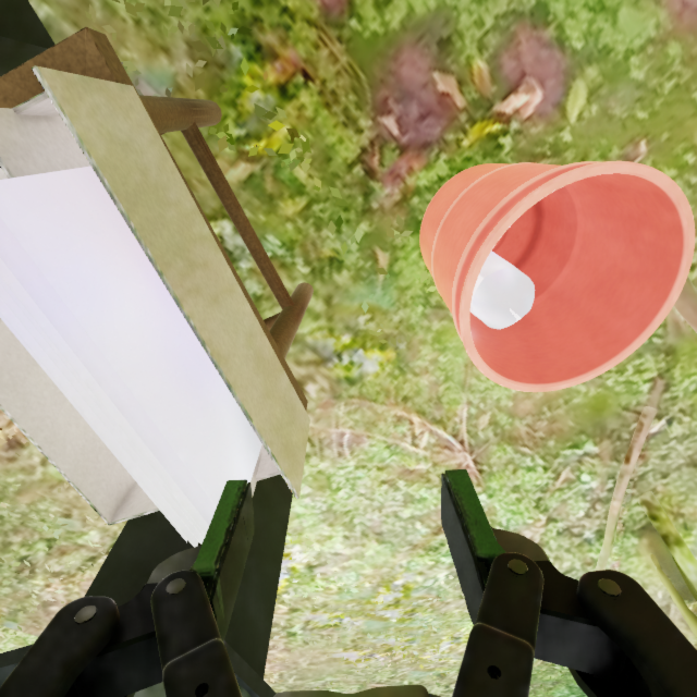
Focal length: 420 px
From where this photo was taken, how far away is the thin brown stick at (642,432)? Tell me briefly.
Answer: I'd say 96.3cm.
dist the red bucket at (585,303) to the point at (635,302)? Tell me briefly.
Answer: I'd say 6.9cm.
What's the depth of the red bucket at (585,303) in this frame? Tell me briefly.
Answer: About 61.4cm from the camera.
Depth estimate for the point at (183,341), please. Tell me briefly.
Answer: 23.0cm or so.
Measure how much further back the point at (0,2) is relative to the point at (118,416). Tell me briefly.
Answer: Roughly 22.5cm.
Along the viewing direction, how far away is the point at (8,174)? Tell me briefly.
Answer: It's 19.5cm away.
